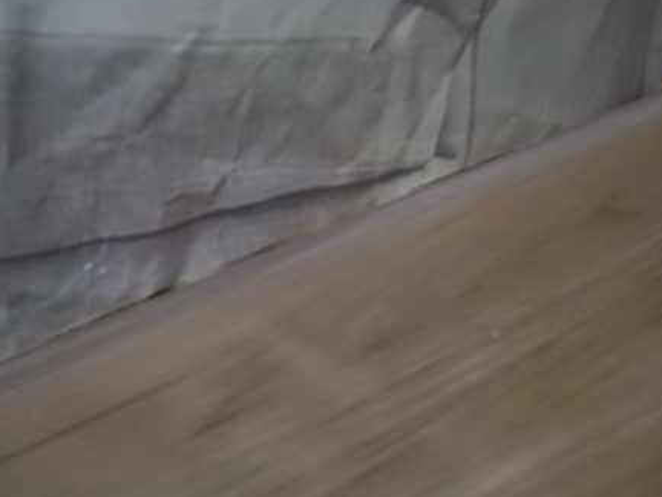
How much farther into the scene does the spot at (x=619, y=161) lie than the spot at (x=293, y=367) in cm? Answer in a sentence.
The distance from the camera to the spot at (x=619, y=161) exceeds that to the spot at (x=293, y=367) by 15.2 cm.
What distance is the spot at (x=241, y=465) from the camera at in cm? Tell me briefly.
The camera depth at the spot at (x=241, y=465) is 41.3 cm.
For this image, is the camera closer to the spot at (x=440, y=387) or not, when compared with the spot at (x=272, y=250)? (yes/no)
Yes.
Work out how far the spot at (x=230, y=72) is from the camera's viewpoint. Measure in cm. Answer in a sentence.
From the viewpoint of this photo, the spot at (x=230, y=72) is 46.9 cm away.
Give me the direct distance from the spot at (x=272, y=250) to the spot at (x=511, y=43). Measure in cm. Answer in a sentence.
The distance from the spot at (x=272, y=250) to the spot at (x=511, y=43) is 17.7 cm.
